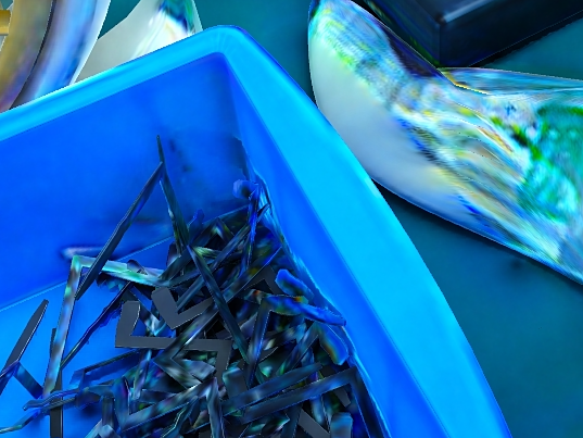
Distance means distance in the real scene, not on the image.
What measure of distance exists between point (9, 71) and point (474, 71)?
0.135 m

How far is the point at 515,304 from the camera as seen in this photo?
0.721 ft

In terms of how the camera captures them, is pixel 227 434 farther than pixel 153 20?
No

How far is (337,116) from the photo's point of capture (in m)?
0.257

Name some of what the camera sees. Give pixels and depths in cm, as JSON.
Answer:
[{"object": "shiny plastic packet", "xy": [570, 157], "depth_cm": 22.5}]

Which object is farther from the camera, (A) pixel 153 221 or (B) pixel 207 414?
(A) pixel 153 221

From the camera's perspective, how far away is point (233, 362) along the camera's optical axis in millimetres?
198

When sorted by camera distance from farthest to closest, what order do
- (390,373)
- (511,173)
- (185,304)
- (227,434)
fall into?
1. (511,173)
2. (185,304)
3. (227,434)
4. (390,373)

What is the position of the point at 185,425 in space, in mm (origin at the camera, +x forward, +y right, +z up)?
(186, -24, -46)

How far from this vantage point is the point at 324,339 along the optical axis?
0.610 feet

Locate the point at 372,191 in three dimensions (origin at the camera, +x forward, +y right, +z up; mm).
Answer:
(169, 16, 5)

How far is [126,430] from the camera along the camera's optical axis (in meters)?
0.193

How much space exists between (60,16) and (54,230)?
55mm

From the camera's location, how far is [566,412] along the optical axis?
20.1cm

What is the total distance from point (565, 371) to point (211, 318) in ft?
0.291

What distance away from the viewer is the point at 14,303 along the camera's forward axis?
0.234 m

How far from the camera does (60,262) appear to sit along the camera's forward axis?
23.0cm

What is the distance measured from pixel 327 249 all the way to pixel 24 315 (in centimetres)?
10.3
